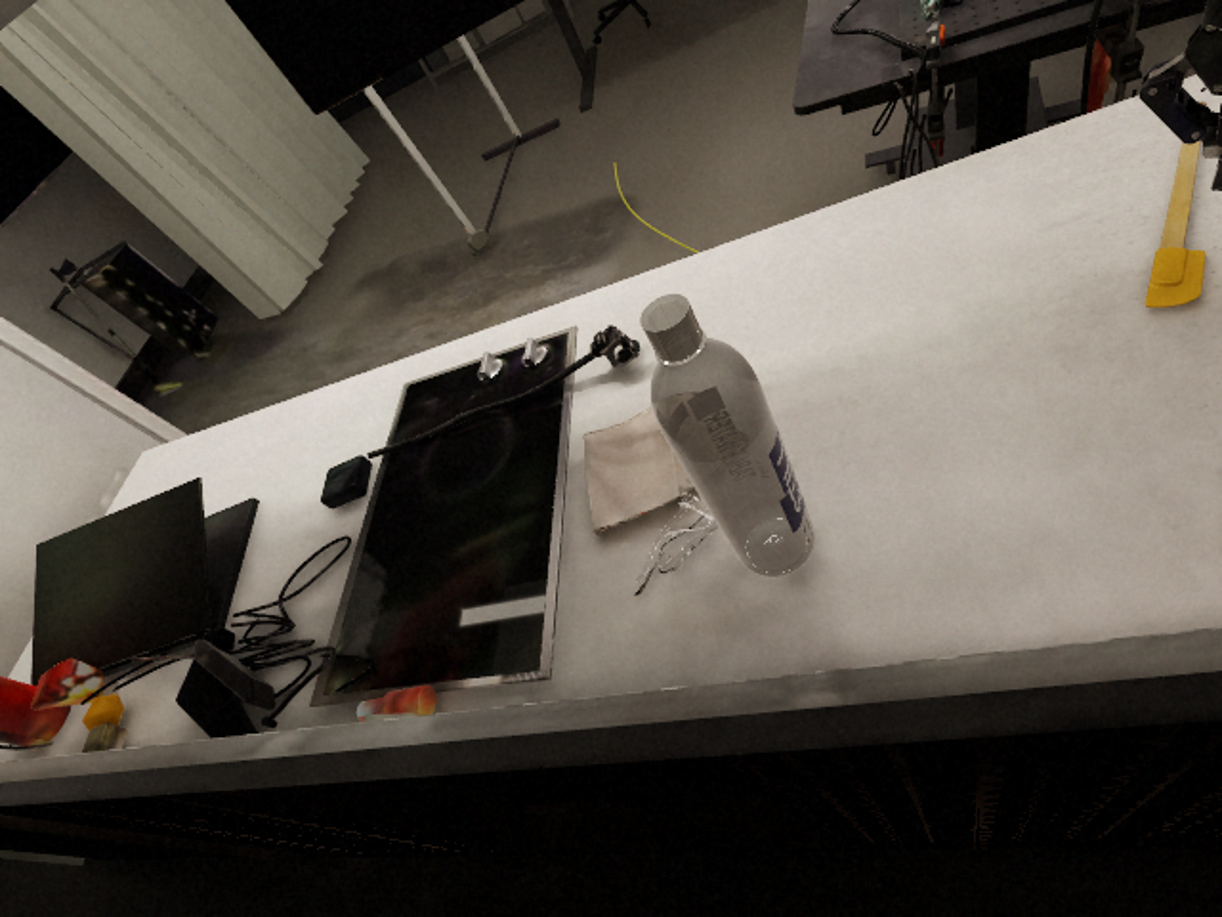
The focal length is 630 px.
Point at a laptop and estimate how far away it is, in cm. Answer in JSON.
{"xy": [193, 564], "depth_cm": 85.6}
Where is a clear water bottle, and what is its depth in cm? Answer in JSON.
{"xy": [730, 413], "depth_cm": 38.5}
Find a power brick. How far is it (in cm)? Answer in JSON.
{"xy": [210, 690], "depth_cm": 74.4}
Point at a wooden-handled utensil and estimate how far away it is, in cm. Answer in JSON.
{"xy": [1184, 264], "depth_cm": 55.3}
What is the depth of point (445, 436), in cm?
86.6
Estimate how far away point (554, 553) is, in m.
0.670
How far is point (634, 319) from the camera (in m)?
0.845
